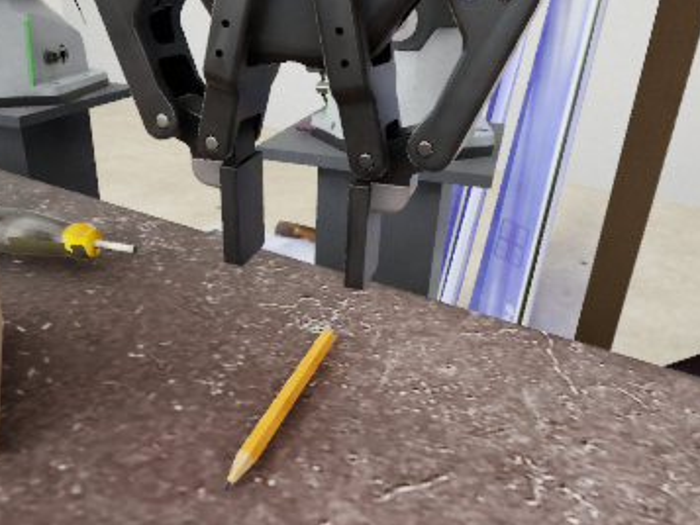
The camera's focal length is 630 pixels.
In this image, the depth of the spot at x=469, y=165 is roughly 0.590 meters.
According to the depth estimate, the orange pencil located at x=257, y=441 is 0.221 meters from the camera.
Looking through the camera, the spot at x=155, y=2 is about 0.201 meters away.
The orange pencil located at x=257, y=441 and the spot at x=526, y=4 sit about 0.161 meters from each other.
